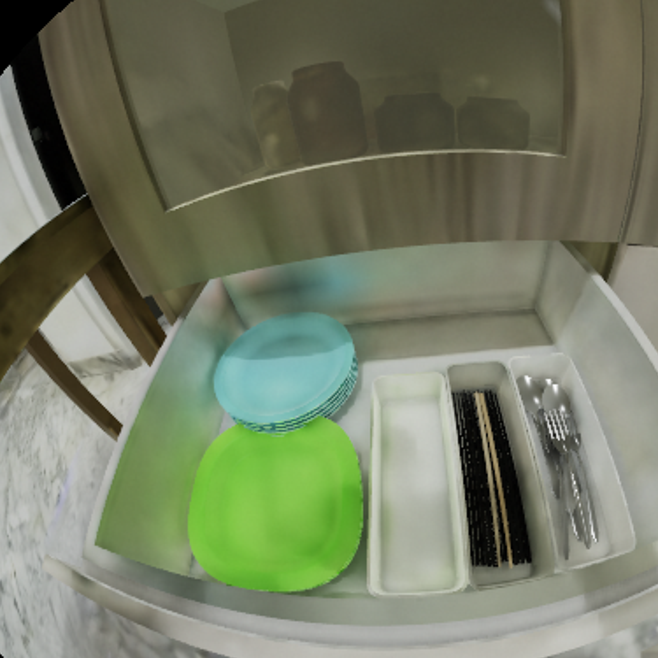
Between the white tray at x=400, y=455 and the spot at x=165, y=579, the one more in the foreground is the spot at x=165, y=579.
Measured from the camera, the spot at x=481, y=536 is 262 mm away.
Looking at the spot at x=383, y=632 and the spot at x=336, y=202, the camera sits closer to the spot at x=383, y=632.
Comparing how far the spot at x=364, y=351 and the spot at x=344, y=530 are from the camera, the nearer is the spot at x=344, y=530.
